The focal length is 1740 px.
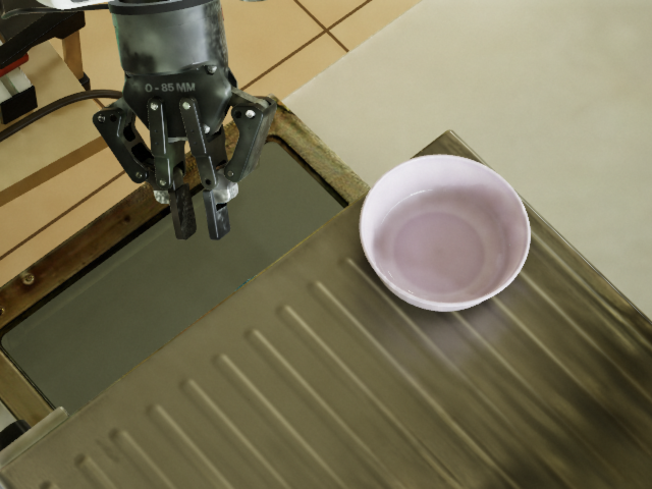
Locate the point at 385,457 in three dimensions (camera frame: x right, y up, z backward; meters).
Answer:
(0.039, -0.141, -1.149)

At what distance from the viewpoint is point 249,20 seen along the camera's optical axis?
2.74m

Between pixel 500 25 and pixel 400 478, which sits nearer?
pixel 400 478

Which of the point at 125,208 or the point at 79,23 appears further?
the point at 79,23

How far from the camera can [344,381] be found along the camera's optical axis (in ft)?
3.84

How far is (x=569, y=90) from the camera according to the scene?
62.87 inches

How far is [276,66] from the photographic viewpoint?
269.8cm

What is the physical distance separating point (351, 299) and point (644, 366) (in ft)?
0.67

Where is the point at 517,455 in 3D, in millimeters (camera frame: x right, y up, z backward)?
(127, -140, -1155)

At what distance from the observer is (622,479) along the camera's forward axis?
45.35 inches

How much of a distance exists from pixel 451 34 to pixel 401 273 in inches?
18.49

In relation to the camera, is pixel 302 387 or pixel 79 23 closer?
pixel 302 387

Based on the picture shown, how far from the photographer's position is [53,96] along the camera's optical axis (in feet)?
5.72

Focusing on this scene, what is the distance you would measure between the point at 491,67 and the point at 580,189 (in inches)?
5.78

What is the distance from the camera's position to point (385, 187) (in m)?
1.21

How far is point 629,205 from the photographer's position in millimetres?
1544

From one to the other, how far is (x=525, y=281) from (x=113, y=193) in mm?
1442
